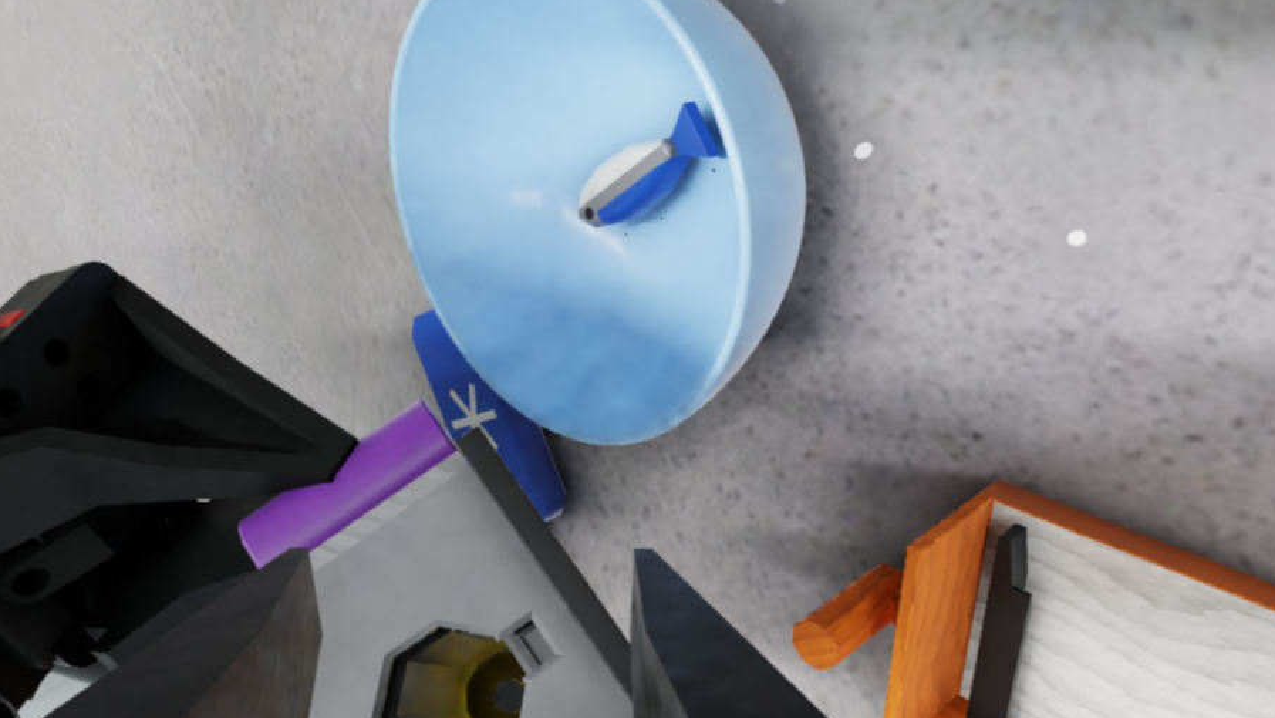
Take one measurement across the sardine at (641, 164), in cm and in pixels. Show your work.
Real size ≈ 1.7 cm
Endpoints: (627, 146), (665, 197)
Size in the image = √((665 - 627)² + (197 - 146)²) = 64 px
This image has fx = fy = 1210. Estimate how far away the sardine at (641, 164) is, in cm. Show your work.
Distance from the camera = focal length · real size / size in the image = 1210 · 1.7 / 64 = 32.1 cm
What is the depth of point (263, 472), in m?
0.22
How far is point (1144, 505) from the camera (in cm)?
27.3
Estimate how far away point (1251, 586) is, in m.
0.26
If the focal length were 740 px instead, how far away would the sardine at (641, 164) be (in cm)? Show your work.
Distance from the camera = focal length · real size / size in the image = 740 · 1.7 / 64 = 19.7 cm
